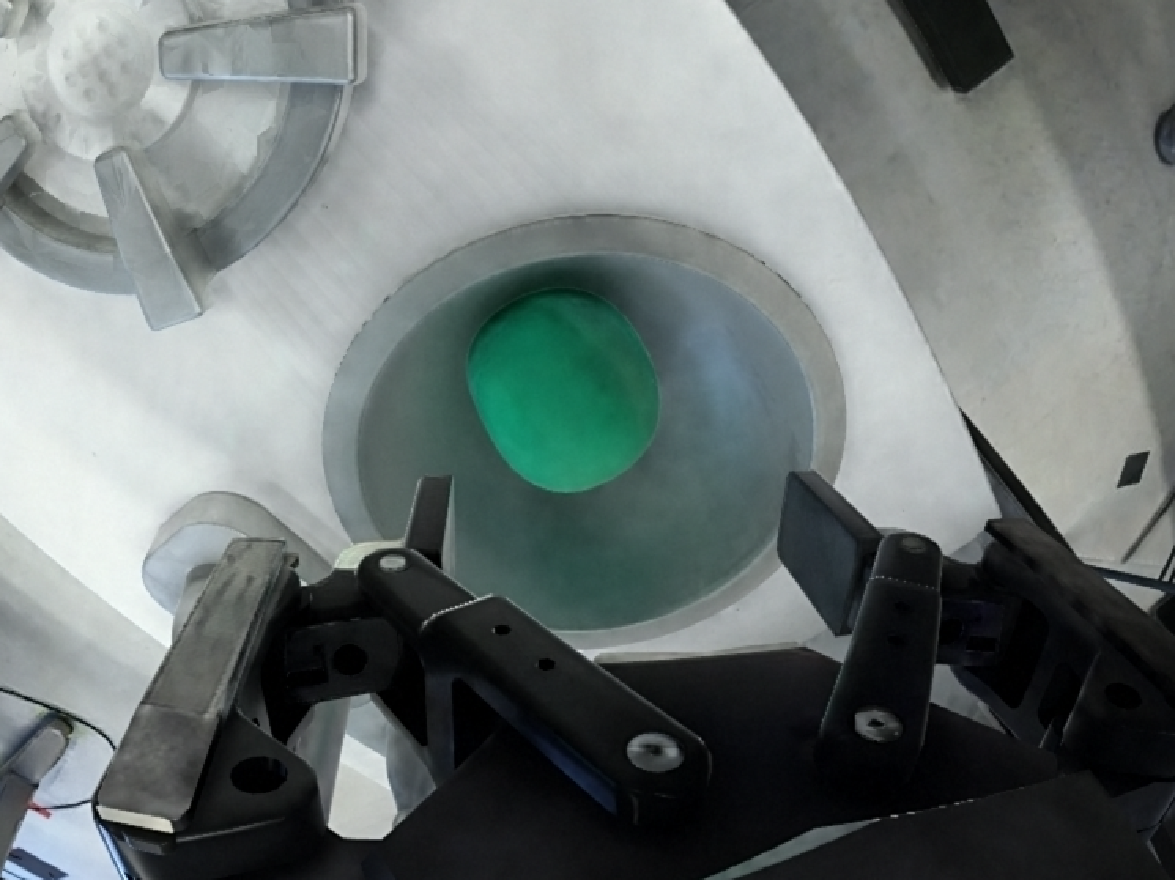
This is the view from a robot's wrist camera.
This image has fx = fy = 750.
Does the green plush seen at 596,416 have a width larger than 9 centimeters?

nope

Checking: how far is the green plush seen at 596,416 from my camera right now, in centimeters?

approx. 22.1 centimeters

